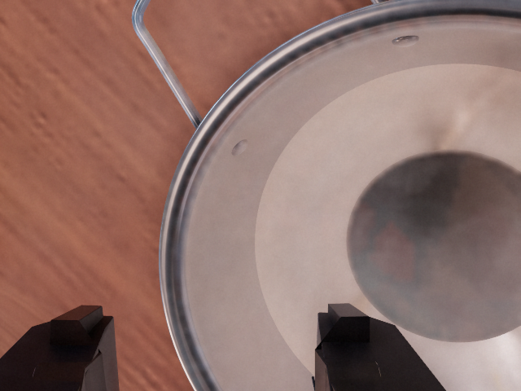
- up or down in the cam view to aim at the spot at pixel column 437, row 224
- Up.
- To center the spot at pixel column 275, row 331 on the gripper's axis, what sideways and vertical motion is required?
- 0.4 inches to the right, 0.5 inches down.
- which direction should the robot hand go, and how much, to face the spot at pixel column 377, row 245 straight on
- 1.2 inches to the right, 0.3 inches up.
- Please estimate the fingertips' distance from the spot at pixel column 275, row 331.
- 1.3 inches.
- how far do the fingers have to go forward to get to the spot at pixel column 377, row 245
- 1.3 inches.
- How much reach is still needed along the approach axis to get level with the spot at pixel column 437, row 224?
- 1.1 inches.
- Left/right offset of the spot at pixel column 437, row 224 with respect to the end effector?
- 1.6 inches to the right.
